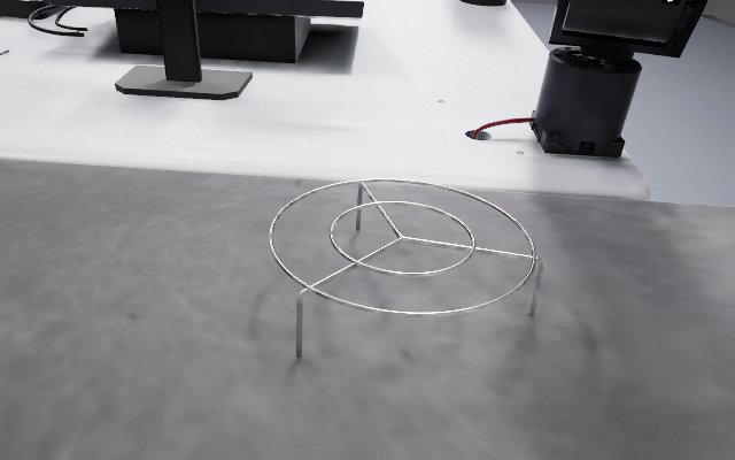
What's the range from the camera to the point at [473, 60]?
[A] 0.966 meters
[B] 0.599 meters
[B] 0.599 meters
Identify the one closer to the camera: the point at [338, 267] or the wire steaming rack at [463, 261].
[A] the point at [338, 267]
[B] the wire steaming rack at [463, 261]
[B] the wire steaming rack at [463, 261]
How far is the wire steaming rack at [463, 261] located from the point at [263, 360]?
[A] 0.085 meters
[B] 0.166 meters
[A] 0.085 meters
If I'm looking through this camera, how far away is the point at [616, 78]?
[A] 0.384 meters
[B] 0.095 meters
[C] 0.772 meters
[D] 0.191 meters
[A] 0.384 meters
